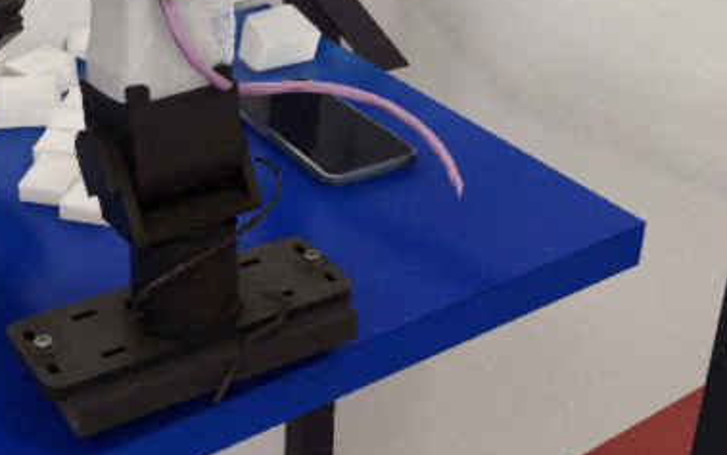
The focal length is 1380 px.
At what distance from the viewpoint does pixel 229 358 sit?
0.789m

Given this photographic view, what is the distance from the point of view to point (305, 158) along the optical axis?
103.7cm

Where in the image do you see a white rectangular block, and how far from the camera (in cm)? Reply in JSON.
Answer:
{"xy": [52, 183], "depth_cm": 98.6}

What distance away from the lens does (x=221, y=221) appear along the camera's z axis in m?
0.782

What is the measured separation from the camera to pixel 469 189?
1.030 m

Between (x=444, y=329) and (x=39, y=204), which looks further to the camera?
(x=39, y=204)

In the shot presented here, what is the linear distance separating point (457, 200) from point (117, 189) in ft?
1.110

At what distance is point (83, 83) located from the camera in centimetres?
76.4

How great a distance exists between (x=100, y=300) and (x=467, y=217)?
11.61 inches

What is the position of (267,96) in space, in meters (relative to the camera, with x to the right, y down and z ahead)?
(-0.078, -0.107, 1.122)

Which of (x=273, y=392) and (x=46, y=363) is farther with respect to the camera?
(x=273, y=392)

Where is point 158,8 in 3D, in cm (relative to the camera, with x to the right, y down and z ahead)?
(-10.7, -11.4, 71.4)

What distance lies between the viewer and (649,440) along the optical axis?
7.231 feet

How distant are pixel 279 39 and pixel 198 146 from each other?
0.450 metres

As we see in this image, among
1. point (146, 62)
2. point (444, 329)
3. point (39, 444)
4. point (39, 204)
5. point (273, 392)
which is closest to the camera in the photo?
point (146, 62)

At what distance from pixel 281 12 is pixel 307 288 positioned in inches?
18.28

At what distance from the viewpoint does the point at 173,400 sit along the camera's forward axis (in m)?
0.780

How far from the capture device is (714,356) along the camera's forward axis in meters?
1.132
